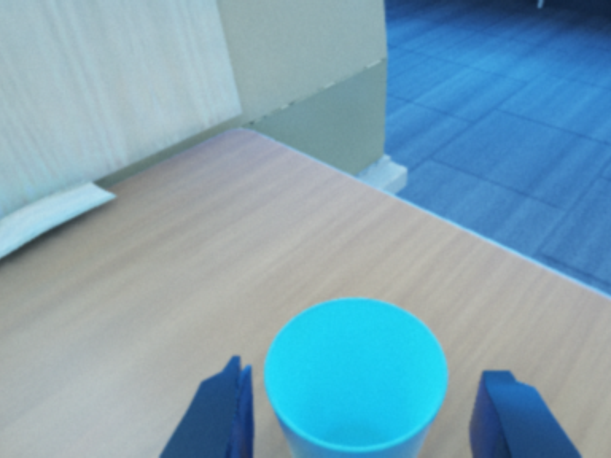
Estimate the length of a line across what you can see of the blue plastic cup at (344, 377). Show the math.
Real size ≈ 4.3 cm
Opposite edges: (264, 377), (446, 377)
Size in the image = 446 - 264 = 182 px
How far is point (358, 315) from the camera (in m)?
0.140
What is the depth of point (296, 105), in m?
0.374
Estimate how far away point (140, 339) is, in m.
0.195
